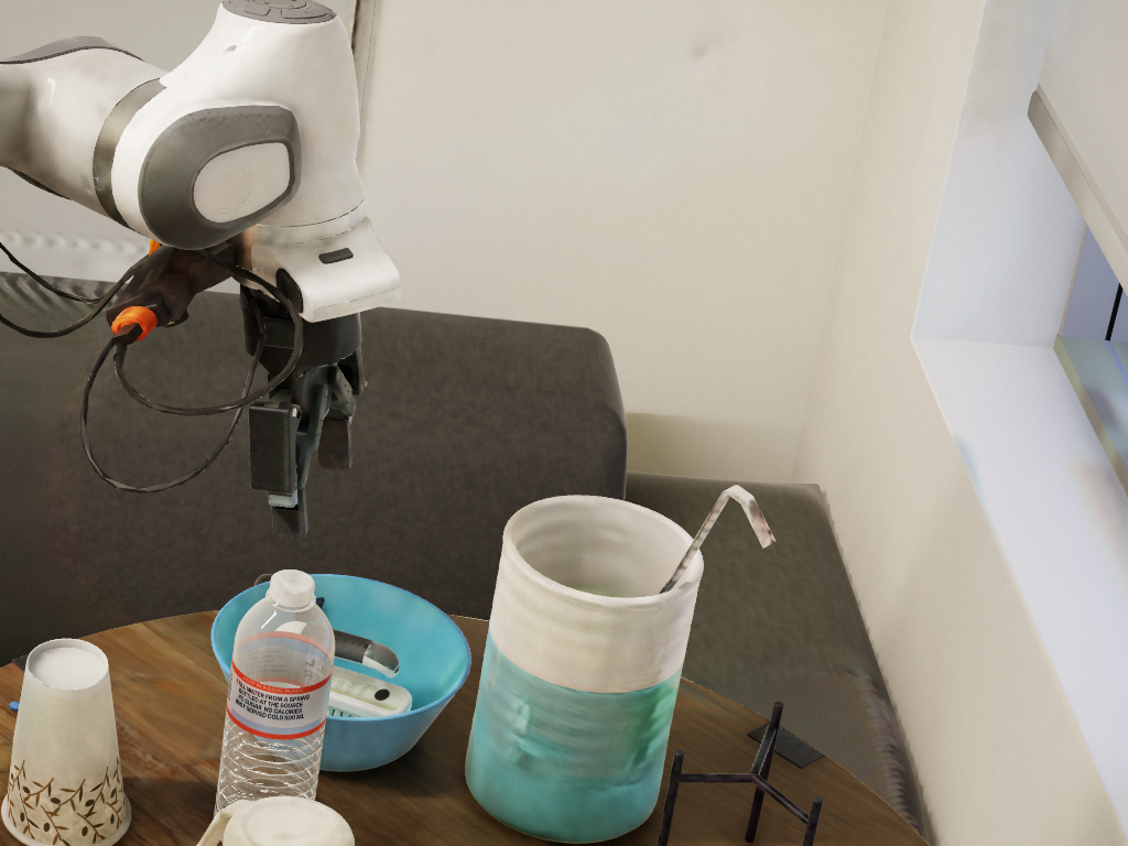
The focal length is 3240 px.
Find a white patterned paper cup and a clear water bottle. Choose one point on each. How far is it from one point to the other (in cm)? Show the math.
White patterned paper cup: at (54, 806), depth ~ 203.7 cm
Clear water bottle: at (272, 682), depth ~ 200.0 cm
Gap across the image ~ 16.2 cm
Depth gap = 203.7 - 200.0 = 3.7 cm
Distance = sqrt(gap across the image**2 + depth gap**2) = sqrt(16.2**2 + 3.7**2) = 16.6 cm
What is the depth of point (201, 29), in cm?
343.4
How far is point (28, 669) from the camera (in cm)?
202.0
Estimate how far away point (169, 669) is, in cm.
224.5
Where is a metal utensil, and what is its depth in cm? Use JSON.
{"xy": [751, 511], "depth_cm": 200.5}
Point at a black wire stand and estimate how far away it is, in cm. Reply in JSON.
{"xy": [768, 748], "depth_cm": 210.0}
